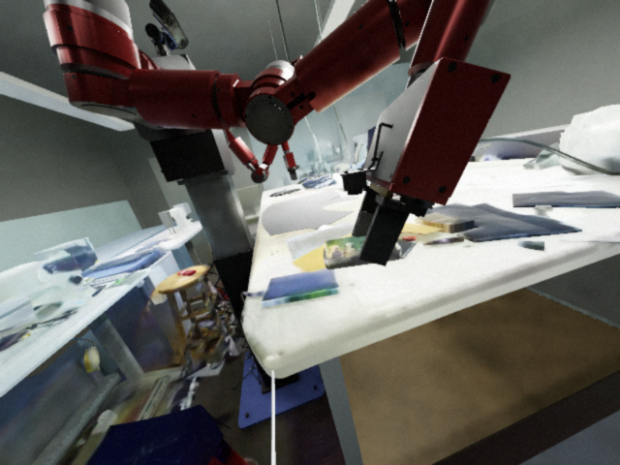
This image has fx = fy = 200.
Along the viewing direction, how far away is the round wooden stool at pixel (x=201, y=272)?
about 123.6 cm
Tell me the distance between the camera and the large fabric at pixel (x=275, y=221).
about 87.5 cm
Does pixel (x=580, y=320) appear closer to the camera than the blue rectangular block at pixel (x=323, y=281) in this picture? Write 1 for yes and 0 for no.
0
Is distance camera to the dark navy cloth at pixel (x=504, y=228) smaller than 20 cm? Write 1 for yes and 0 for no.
0
